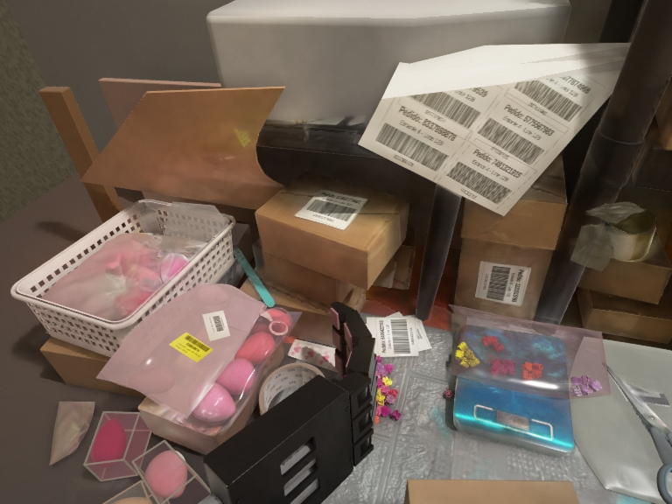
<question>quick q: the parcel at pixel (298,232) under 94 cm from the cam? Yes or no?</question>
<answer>Yes.</answer>
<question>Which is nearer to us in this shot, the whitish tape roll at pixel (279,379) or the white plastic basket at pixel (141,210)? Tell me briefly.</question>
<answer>The whitish tape roll is closest.</answer>
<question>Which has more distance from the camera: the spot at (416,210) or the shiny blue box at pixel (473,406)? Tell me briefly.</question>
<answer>The spot at (416,210) is further.</answer>
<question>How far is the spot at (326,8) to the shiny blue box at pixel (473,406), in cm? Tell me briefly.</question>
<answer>approx 50.1 cm</answer>
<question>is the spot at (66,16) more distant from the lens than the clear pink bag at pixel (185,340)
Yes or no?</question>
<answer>Yes.</answer>
